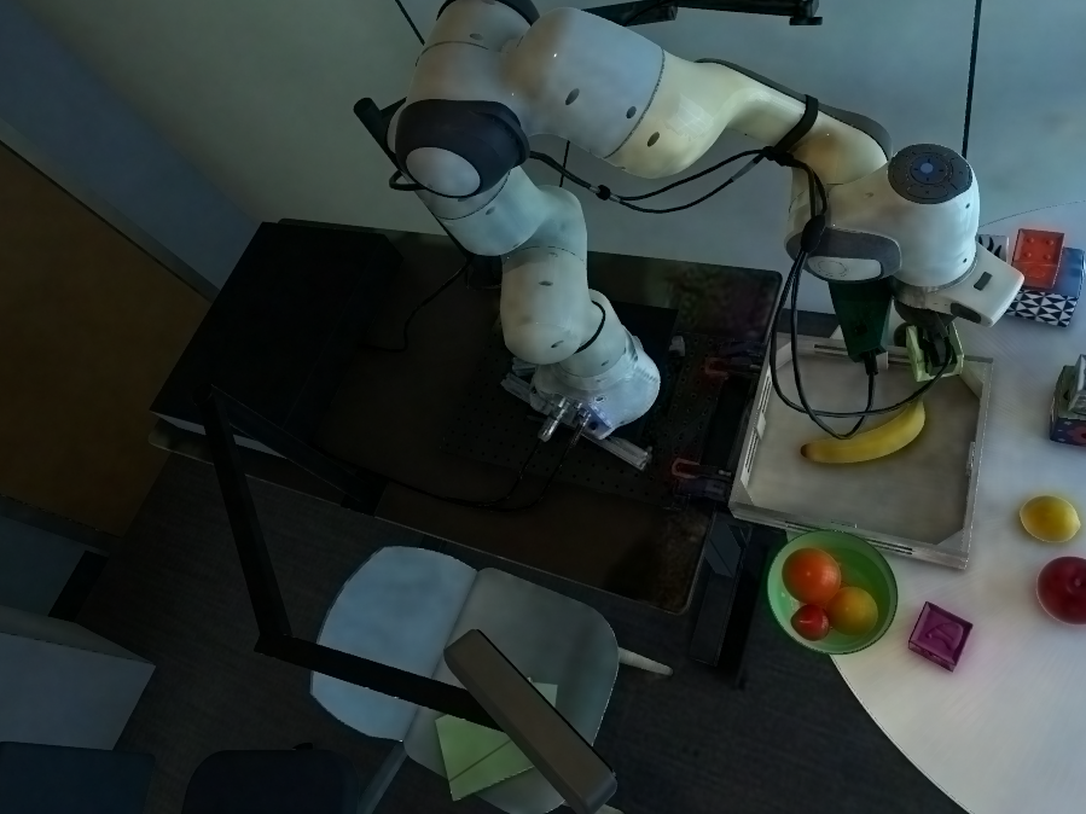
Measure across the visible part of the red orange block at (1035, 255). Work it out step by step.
Real size ≈ 7.4 cm
Endpoints: (1030, 286), (1041, 230)
Size in pixels = sqrt((1041 - 1030)^2 + (286 - 230)^2) = 57 px
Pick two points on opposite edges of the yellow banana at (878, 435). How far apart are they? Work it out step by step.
Real size ≈ 15.6 cm
Endpoints: (818, 461), (925, 416)
Size in pixels = sqrt((925 - 818)^2 + (461 - 416)^2) = 116 px
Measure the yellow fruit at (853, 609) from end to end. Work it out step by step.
Real size ≈ 6.2 cm
Endpoints: (834, 629), (869, 594)
Size in pixels = sqrt((869 - 834)^2 + (629 - 594)^2) = 49 px
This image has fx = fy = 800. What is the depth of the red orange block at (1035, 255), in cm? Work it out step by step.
Distance from the camera = focal length * real size / size in pixels = 800 * 7.4 / 57 = 103.9 cm
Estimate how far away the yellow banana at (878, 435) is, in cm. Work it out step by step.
Distance from the camera = focal length * real size / size in pixels = 800 * 15.6 / 116 = 107.6 cm
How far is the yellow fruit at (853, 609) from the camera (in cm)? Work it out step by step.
Distance from the camera = focal length * real size / size in pixels = 800 * 6.2 / 49 = 101.2 cm
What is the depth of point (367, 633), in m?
1.687
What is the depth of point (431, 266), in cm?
166.7
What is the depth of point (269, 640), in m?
0.846
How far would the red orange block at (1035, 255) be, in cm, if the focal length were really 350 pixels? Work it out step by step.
Distance from the camera = focal length * real size / size in pixels = 350 * 7.4 / 57 = 45.4 cm
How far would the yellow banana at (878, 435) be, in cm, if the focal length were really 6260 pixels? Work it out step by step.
Distance from the camera = focal length * real size / size in pixels = 6260 * 15.6 / 116 = 841.9 cm
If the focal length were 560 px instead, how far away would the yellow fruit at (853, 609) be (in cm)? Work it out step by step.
Distance from the camera = focal length * real size / size in pixels = 560 * 6.2 / 49 = 70.9 cm
